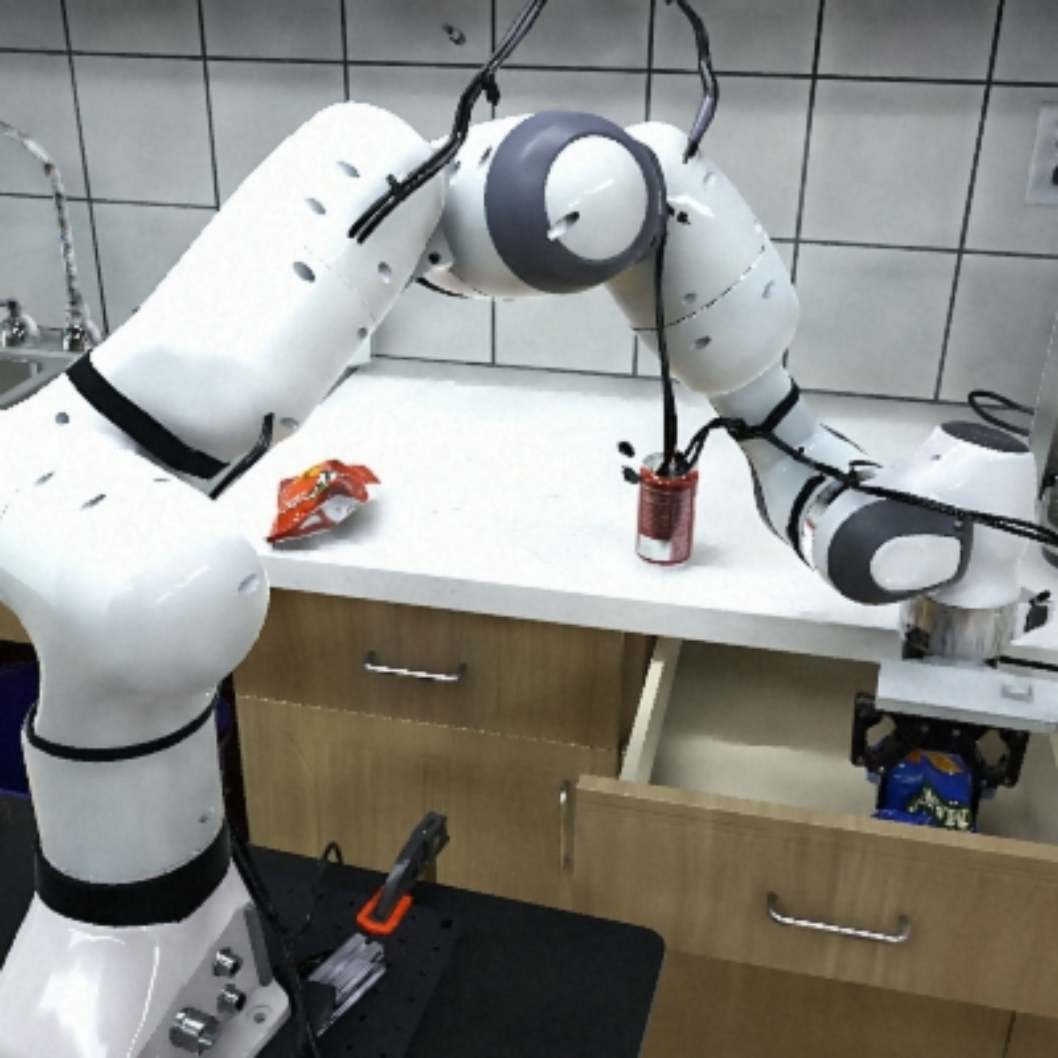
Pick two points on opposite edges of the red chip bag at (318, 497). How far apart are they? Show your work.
Physical size ≈ 11.9 cm
Opposite edges: (272, 518), (375, 474)
Size in pixels = √((375 - 272)² + (518 - 474)²) = 112 px
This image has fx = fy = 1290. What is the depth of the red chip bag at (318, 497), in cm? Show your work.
Distance = focal length · physical size / size in pixels = 1290 · 11.9 / 112 = 137.1 cm
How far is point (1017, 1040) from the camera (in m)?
1.38
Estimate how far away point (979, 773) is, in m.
1.08
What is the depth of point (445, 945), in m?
0.94
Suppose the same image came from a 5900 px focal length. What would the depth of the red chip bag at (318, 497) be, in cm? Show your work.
Distance = focal length · physical size / size in pixels = 5900 · 11.9 / 112 = 626.9 cm
